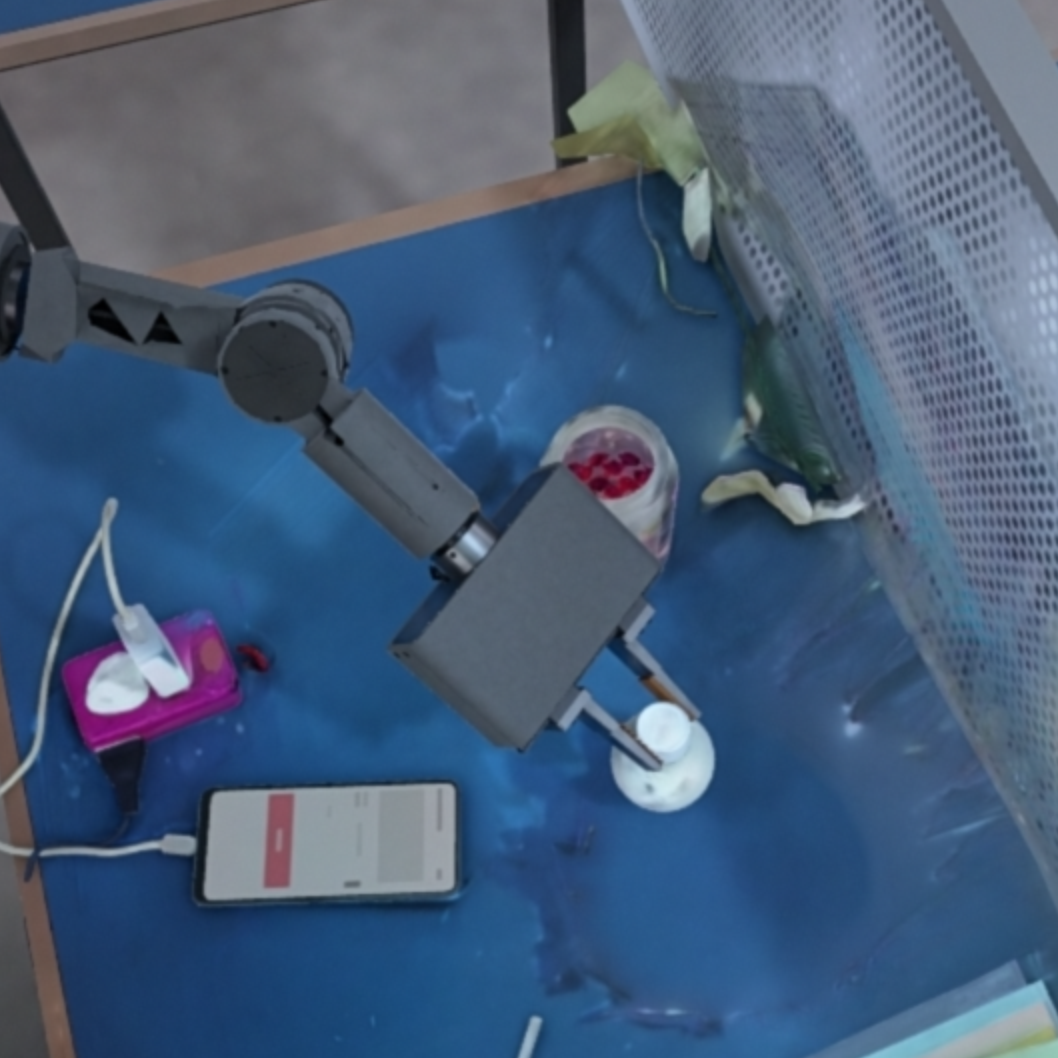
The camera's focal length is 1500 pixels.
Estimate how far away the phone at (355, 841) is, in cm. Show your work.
True size ≈ 16.1 cm
Opposite edges: (196, 847), (459, 838)
Apparent size = √((459 − 196)² + (847 − 838)²) = 263 px
Distance = focal length × true size ÷ apparent size = 1500 × 16.1 ÷ 263 = 91.8 cm
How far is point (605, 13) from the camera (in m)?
2.26
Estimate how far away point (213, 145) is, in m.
2.13
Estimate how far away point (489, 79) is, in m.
2.20
